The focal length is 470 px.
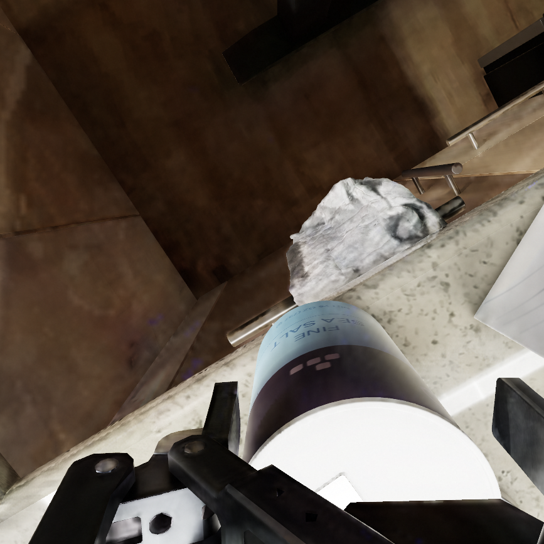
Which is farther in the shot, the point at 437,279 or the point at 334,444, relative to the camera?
the point at 437,279

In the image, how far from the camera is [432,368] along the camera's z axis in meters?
0.275

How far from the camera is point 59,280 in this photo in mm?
560

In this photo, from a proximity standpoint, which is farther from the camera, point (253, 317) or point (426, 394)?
point (253, 317)

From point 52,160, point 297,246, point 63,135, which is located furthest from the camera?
point 63,135

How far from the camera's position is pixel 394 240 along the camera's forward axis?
32.9cm

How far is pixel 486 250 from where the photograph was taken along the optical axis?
263 millimetres

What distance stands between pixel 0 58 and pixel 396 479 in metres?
0.906

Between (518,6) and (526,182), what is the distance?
1.016 m

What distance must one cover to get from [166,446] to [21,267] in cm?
45.5

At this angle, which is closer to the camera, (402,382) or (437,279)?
(402,382)

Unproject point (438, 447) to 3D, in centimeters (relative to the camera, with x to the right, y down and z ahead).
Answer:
(5.0, 5.3, 13.7)

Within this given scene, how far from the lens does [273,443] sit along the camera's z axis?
0.448ft

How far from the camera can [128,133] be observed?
1.093 meters

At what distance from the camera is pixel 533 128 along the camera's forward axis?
2.040 feet

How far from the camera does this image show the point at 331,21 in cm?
92.6

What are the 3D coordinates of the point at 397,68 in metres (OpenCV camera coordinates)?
(0.286, -0.462, 1.058)

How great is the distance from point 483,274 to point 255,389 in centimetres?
15.2

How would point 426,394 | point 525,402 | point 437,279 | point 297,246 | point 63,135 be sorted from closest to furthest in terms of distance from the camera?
point 525,402, point 426,394, point 437,279, point 297,246, point 63,135

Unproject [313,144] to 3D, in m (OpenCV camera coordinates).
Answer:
(0.098, -0.295, 1.089)

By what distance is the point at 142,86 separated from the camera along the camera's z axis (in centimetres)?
107.6

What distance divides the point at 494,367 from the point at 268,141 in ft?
2.959

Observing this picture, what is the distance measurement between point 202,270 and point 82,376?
0.661m
